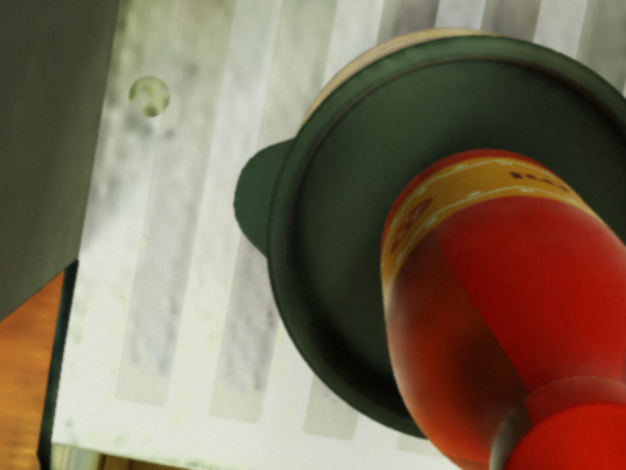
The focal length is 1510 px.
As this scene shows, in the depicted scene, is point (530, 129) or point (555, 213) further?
point (530, 129)

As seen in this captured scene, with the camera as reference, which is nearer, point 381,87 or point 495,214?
point 495,214

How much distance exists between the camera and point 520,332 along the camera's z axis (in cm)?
14.8

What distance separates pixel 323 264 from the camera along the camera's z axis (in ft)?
0.76

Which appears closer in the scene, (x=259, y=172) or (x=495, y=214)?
(x=495, y=214)

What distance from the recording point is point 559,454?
125 mm

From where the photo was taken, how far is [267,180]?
224 mm

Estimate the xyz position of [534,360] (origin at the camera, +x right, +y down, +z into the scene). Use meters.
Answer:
(0.021, 0.012, 0.143)

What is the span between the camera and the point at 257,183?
0.22 m

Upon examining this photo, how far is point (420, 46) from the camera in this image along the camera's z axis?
21.9 cm

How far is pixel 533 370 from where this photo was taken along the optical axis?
0.466 feet

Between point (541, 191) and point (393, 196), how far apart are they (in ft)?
0.16

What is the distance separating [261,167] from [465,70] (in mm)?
34

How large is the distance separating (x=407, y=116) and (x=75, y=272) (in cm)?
8.7

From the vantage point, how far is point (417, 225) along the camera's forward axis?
18.7cm

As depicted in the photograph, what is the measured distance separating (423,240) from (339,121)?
0.176ft

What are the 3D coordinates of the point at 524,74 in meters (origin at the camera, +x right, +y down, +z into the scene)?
(0.032, -0.024, 0.225)
